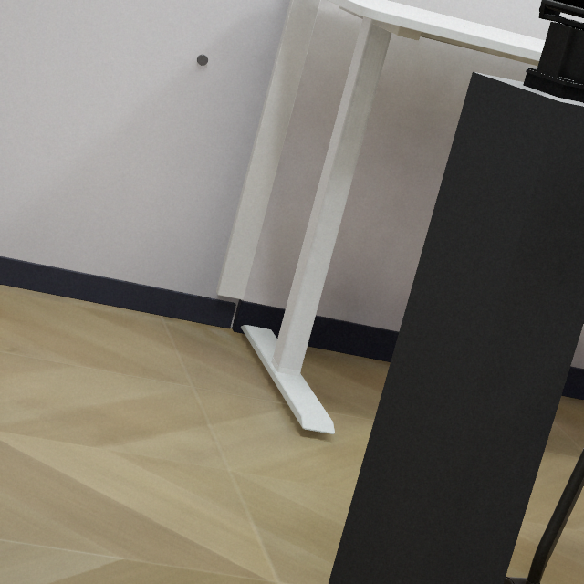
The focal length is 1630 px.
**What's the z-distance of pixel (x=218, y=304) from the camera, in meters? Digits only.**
3.38

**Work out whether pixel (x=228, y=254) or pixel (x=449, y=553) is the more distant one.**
pixel (x=228, y=254)

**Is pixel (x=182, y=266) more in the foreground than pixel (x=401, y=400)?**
No.

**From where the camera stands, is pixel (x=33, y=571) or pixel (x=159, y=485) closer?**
pixel (x=33, y=571)

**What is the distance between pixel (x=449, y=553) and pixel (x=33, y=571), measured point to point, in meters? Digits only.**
0.53

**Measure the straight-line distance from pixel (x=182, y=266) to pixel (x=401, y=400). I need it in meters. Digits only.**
1.53

